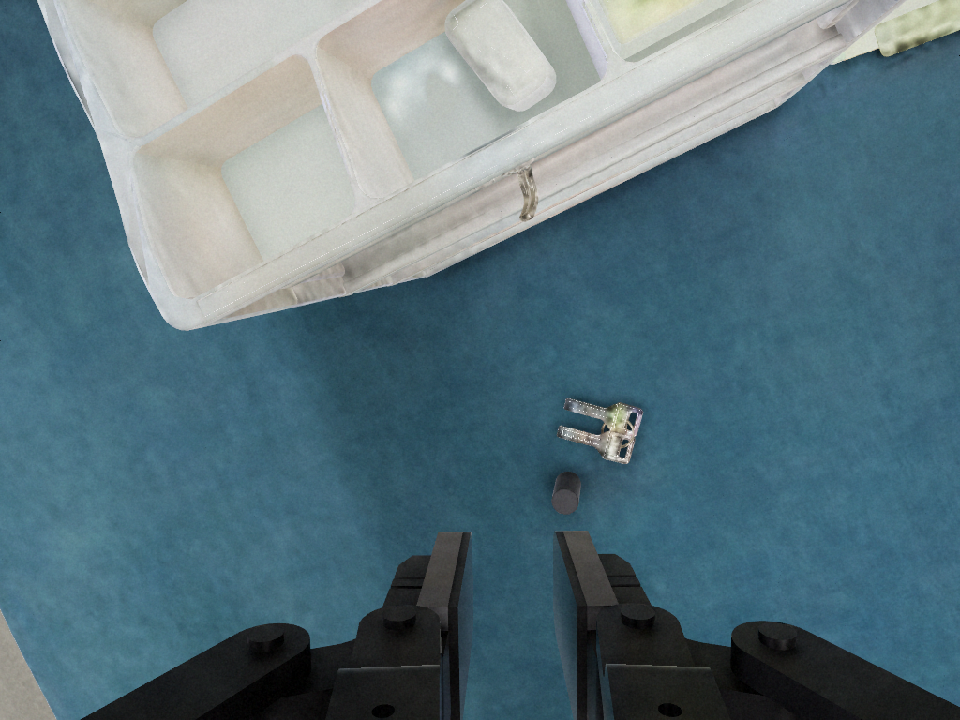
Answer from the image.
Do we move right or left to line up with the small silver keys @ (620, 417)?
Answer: Right
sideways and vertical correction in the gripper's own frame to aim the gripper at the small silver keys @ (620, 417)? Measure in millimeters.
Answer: Right by 66 mm, then down by 20 mm
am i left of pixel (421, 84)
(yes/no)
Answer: No
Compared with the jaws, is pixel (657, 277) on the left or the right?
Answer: Right
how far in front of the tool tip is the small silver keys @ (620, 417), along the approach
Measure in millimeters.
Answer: About 269 mm
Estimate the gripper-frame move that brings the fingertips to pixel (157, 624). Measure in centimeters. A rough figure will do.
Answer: Left by 23 cm, then down by 18 cm, then forward by 33 cm
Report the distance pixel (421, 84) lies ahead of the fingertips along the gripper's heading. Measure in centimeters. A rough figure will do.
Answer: About 9 cm
